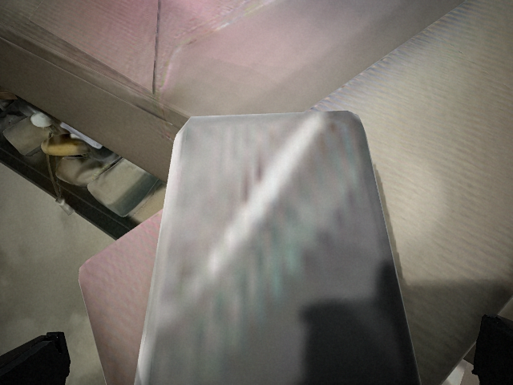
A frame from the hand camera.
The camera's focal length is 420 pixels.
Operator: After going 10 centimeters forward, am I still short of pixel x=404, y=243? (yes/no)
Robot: No.
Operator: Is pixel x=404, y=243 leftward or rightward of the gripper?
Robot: Going by the photo, right.
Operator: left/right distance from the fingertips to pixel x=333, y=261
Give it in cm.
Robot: Best guess: 1.9 centimeters to the right.
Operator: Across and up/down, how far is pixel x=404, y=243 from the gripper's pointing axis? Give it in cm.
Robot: Go 5.9 centimeters to the right and 2.0 centimeters down.
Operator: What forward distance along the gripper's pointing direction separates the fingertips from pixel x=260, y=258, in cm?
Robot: It's 2.9 centimeters.
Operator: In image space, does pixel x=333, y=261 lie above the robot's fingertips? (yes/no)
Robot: Yes.
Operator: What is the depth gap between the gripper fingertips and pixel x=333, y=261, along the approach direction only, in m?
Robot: Looks like 0.027 meters.
